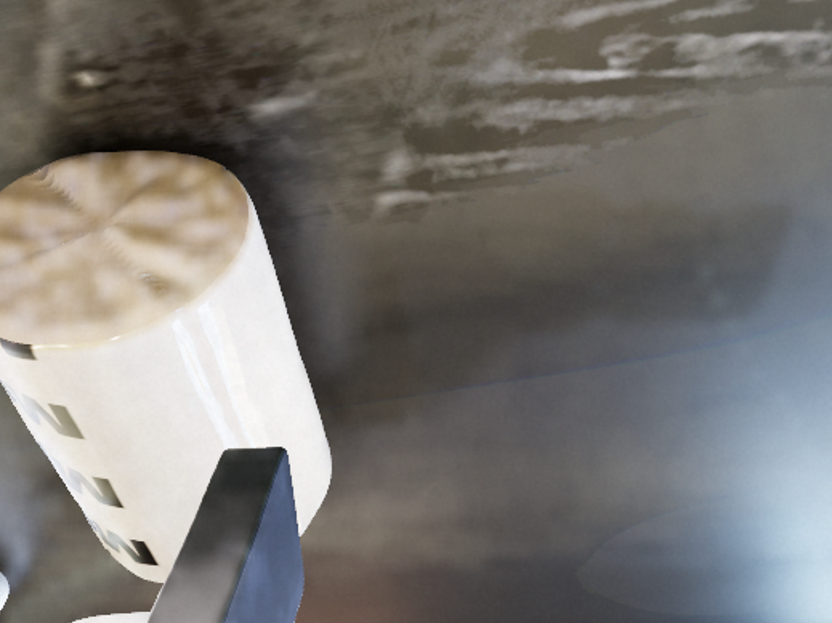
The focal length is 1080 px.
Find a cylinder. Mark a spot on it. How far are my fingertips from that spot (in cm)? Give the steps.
Where the fingertips would meet: at (571, 481), depth ≈ 13.8 cm
Cylinder: at (127, 380), depth ≈ 17.1 cm
Forward = object depth − fingertip depth = 17.1 − 13.8 = 3.3 cm
Right of the fingertips ≈ -6.9 cm
Down from the fingertips ≈ -1.1 cm
Straight-line distance = √(forward² + right² + down²) = √(3.3² + (-6.9)² + (-1.1)²) = 7.7 cm
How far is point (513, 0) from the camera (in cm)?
17.4
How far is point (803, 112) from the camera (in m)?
0.19
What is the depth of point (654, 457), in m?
0.27
